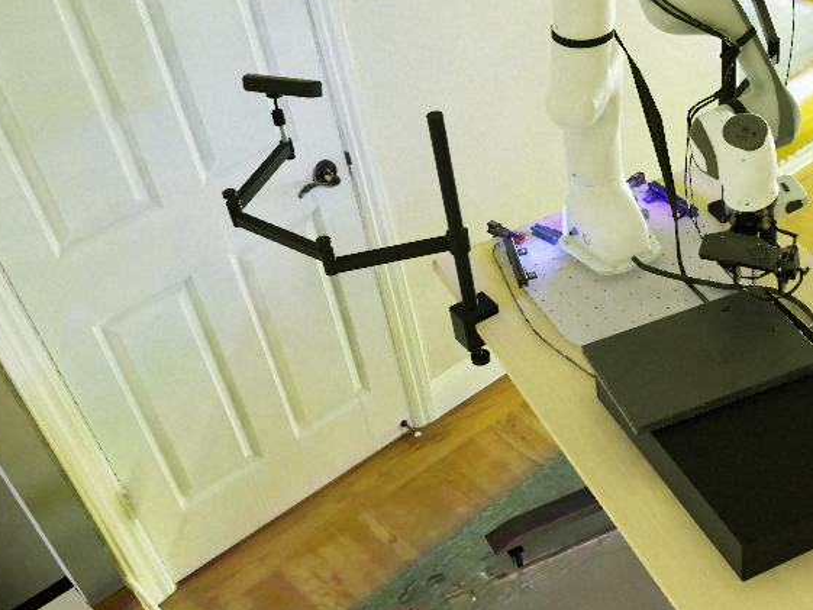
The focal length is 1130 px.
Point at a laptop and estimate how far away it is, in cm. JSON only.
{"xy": [729, 348], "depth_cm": 188.6}
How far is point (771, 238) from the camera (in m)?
1.869
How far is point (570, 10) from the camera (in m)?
1.935
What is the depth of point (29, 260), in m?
2.276
